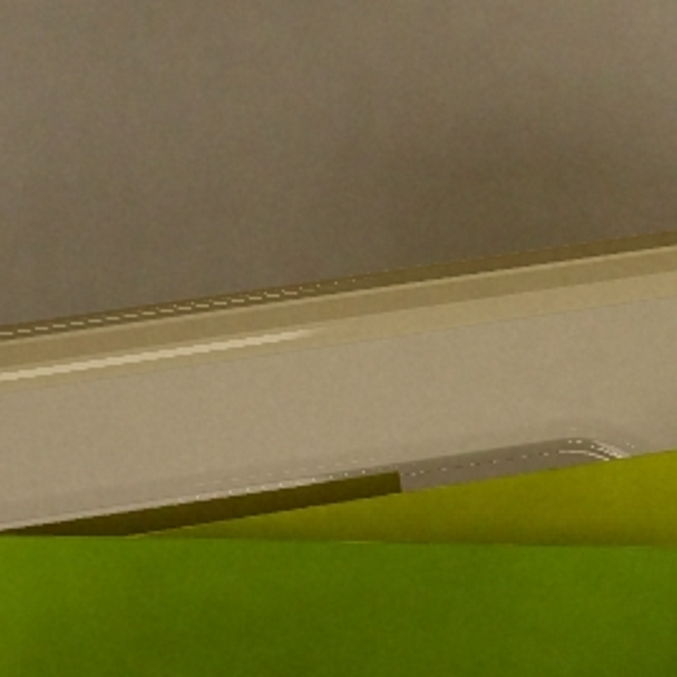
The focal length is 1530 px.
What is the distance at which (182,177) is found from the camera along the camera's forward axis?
16.2 cm

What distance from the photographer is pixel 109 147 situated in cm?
16.1

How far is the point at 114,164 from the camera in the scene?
0.161m

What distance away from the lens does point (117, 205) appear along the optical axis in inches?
6.32

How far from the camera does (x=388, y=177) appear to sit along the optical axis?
0.535ft

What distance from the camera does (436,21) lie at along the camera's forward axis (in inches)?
6.52

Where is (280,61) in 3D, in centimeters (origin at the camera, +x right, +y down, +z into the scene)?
(-0.6, -3.0, 16.4)

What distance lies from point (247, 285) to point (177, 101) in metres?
0.021

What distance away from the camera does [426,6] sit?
0.543ft

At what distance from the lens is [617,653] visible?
137mm

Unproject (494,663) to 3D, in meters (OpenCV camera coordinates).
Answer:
(0.014, 0.028, 0.136)

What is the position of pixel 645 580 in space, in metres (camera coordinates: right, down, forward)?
(0.027, 0.021, 0.138)

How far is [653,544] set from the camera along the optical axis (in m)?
0.143
